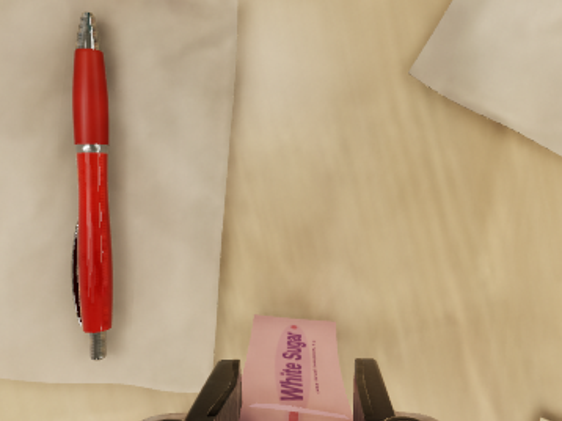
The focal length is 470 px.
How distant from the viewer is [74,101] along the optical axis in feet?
0.616

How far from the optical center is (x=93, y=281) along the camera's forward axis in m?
0.192

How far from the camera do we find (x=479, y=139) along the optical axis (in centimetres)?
19.4

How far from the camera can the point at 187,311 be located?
20.4 cm

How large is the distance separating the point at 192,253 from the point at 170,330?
34 millimetres

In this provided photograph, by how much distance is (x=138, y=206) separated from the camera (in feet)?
0.666

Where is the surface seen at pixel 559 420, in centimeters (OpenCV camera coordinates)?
(12.2, 9.2, 20.1)

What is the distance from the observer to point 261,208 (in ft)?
0.663

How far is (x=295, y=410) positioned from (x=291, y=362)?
0.110 feet

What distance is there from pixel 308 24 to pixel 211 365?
149 millimetres

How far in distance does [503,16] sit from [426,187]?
0.078m

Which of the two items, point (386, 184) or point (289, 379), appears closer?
point (289, 379)

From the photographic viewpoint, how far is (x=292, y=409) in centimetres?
13.8

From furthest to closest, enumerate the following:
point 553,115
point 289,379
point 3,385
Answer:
point 3,385
point 553,115
point 289,379

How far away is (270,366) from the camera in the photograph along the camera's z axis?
0.540 feet

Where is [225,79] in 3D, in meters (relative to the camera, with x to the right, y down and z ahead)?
(-0.023, -0.054, 0.195)

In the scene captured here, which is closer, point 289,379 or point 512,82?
point 289,379
